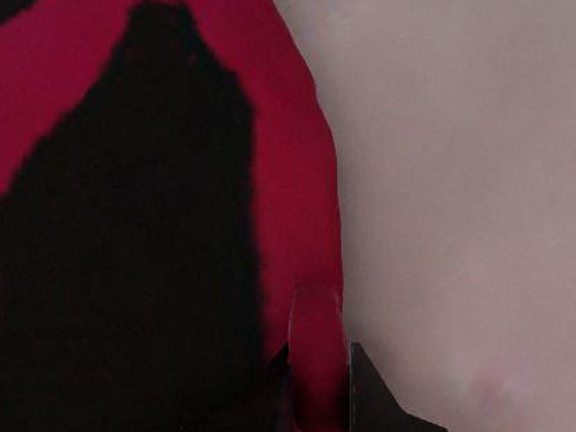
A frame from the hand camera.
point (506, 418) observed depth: 4 in
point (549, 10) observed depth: 6 in
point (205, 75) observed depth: 5 in
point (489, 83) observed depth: 6 in
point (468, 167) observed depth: 5 in
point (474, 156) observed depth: 5 in
